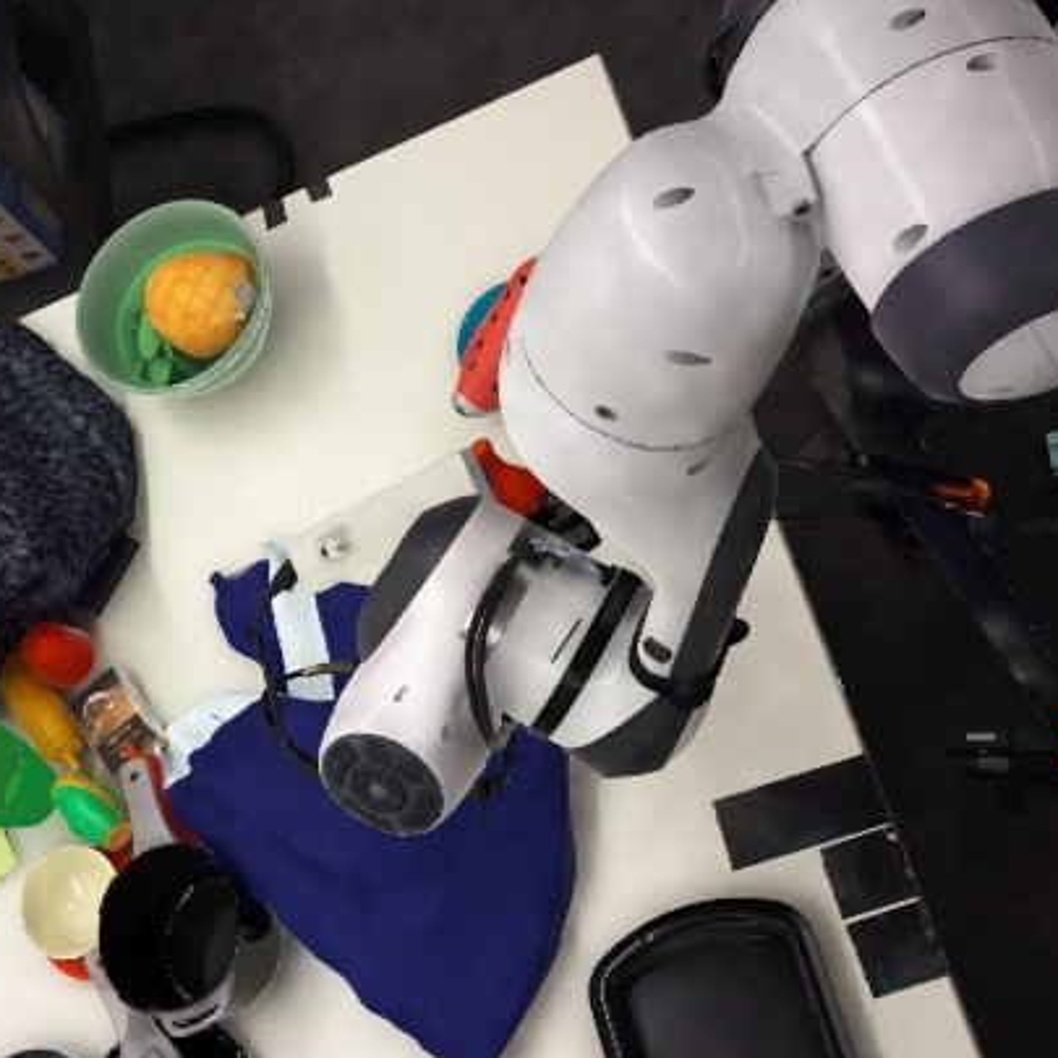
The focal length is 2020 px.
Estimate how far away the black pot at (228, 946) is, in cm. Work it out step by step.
Real span ≈ 11.2 cm
Edge pixels: (99, 957), (218, 857)
Span in pixels = sqrt((218 - 99)^2 + (957 - 857)^2) = 155 px
Distance = focal length * real span / span in pixels = 2020 * 11.2 / 155 = 146.0 cm
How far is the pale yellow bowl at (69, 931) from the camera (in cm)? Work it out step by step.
Real span ≈ 8.1 cm
Edge pixels: (50, 955), (78, 846)
Span in pixels = sqrt((78 - 50)^2 + (955 - 846)^2) = 113 px
Distance = focal length * real span / span in pixels = 2020 * 8.1 / 113 = 144.8 cm
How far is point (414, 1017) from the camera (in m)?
1.35
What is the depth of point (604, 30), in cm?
256.0
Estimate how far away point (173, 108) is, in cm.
279.1
